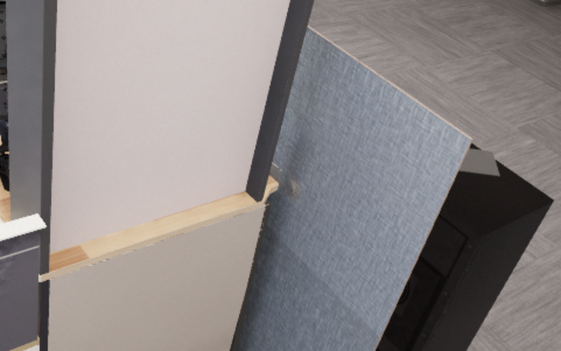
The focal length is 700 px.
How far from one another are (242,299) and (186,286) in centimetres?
15.7

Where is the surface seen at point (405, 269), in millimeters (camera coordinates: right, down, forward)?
(168, 128, 949)

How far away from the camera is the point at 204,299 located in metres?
1.094

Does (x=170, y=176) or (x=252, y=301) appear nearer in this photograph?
(x=170, y=176)

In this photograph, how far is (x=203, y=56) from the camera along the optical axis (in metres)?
0.831

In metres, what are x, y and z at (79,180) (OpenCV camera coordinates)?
(-0.237, 0.005, 0.818)

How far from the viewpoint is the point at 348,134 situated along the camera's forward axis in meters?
0.970

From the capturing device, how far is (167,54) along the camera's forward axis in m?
0.793

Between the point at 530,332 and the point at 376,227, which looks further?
the point at 530,332

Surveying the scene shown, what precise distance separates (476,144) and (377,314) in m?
1.694

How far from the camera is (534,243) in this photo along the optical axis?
215.6 cm

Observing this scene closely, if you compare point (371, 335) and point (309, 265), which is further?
point (309, 265)

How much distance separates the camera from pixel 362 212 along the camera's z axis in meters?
0.986

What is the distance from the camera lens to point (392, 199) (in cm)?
93.7

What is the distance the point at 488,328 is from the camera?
5.931ft

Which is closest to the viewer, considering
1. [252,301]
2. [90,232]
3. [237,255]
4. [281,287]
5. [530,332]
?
[90,232]

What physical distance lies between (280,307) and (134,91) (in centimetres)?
54.0

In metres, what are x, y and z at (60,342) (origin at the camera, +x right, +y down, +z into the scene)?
(-0.296, 0.224, 0.923)

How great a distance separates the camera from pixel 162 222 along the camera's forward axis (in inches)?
37.39

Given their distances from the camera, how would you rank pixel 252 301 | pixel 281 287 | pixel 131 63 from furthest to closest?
pixel 252 301 → pixel 281 287 → pixel 131 63

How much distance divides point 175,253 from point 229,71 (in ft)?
0.893

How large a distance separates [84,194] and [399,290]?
443mm

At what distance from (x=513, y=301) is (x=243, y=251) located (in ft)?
3.617
